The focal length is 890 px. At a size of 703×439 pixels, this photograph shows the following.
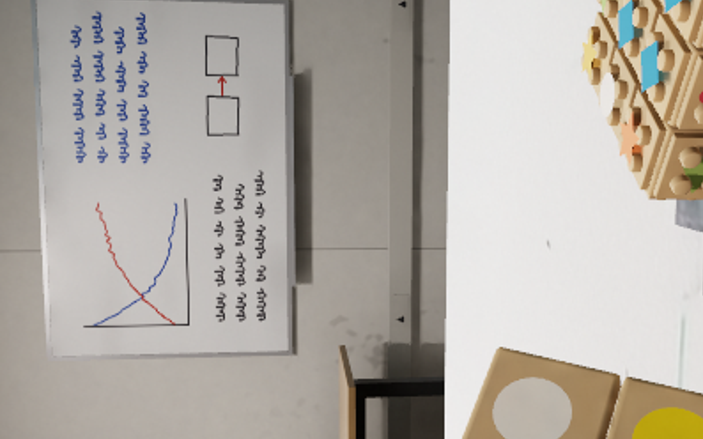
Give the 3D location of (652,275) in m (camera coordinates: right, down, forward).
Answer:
(0.124, 0.023, 0.358)

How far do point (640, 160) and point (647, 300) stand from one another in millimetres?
174

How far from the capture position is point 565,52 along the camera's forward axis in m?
0.481

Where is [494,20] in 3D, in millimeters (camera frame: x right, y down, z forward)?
(106, -146, 657)

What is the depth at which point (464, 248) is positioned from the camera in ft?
2.545

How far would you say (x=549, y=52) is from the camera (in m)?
0.512

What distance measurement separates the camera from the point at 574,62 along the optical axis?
46.5 cm

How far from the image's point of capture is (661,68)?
0.621 ft

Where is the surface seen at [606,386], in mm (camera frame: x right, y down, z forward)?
(55, 36, 188)

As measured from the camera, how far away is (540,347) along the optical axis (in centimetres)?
52.8

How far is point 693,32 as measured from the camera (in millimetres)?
181

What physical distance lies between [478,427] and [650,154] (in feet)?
0.241

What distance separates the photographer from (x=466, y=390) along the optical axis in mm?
767

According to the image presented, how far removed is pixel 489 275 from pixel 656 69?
1.606 ft

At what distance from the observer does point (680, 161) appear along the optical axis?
198 mm
